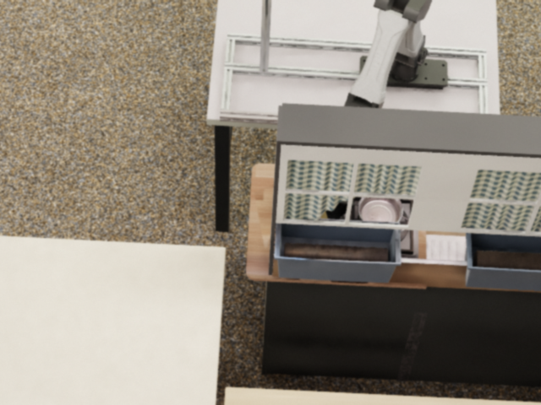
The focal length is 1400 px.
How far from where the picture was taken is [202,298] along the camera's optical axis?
298.2 cm

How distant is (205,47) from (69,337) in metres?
1.258

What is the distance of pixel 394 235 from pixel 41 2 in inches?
62.35

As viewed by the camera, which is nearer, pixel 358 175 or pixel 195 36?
pixel 358 175

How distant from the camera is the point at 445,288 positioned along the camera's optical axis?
117.97 inches

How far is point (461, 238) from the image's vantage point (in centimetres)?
303.4

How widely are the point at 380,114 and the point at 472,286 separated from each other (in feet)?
1.757

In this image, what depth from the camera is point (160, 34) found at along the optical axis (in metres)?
3.950

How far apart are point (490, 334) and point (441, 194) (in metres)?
0.636

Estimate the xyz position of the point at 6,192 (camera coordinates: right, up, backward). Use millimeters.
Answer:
(-692, 25, -3672)

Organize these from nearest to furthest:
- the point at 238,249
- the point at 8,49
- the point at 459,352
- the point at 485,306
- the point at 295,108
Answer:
the point at 295,108 → the point at 485,306 → the point at 459,352 → the point at 238,249 → the point at 8,49

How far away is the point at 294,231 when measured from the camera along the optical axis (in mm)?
2895

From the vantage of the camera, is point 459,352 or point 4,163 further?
point 4,163

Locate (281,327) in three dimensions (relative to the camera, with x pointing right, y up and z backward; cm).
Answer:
(2.6, -28.7, -319.6)

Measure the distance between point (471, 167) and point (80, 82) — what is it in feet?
5.209

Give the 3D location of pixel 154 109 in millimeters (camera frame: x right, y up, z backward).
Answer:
(-317, 255, -3820)

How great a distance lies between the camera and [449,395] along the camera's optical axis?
341.8 cm

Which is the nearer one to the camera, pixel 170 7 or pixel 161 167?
pixel 161 167

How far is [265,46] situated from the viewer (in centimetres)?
310.2

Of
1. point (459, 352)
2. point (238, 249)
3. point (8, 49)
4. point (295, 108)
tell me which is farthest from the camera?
point (8, 49)

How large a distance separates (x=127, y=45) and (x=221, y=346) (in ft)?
3.153

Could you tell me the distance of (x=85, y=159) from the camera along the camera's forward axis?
3732 millimetres

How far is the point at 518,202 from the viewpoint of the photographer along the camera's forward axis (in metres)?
2.676
